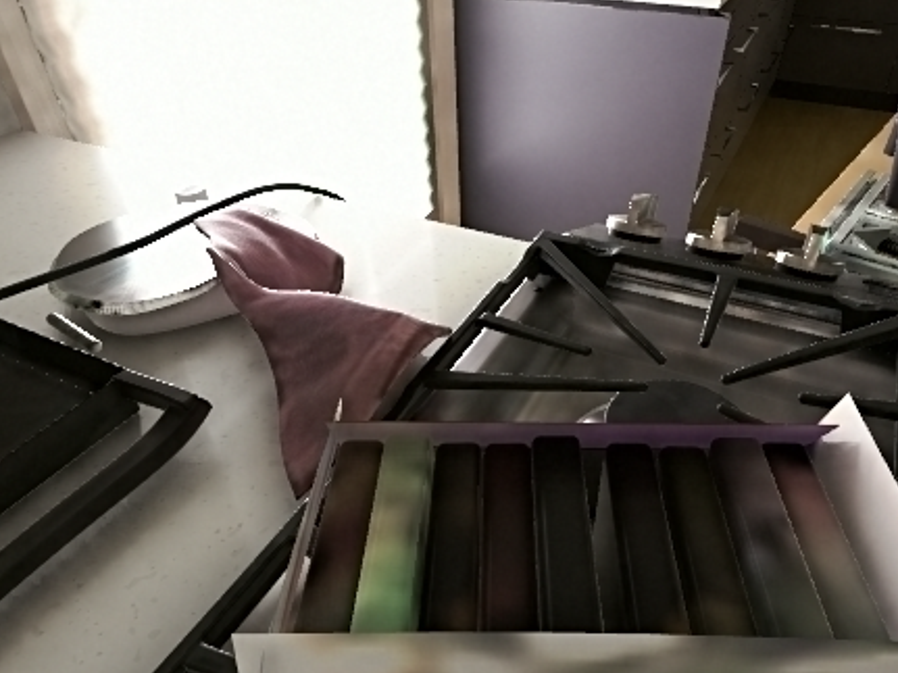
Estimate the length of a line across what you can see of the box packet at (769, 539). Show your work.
Actual size ≈ 1.4 cm
Edges: (735, 552), (793, 531)
Apparent size = √((793 - 735)² + (552 - 531)²) = 62 px
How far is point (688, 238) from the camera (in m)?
0.551
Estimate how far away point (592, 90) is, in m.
1.621
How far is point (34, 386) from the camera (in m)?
0.431
